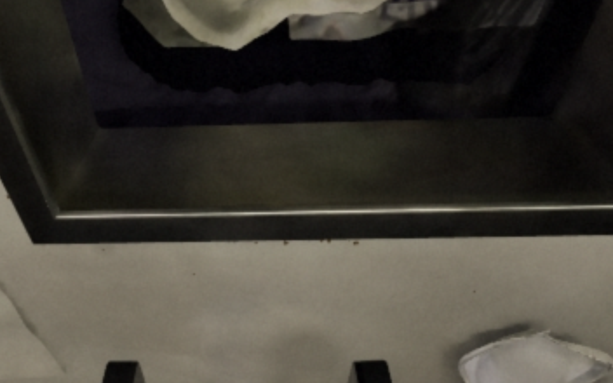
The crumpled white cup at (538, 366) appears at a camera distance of 281 millimetres.
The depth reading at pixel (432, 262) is 240 millimetres.
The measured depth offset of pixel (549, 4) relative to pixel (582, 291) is 157 millimetres.
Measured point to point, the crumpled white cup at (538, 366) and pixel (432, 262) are 107 millimetres apart.
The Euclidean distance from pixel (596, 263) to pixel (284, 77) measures 332 millimetres.
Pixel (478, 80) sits 497 millimetres from the camera.
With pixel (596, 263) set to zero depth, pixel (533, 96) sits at 190 millimetres.
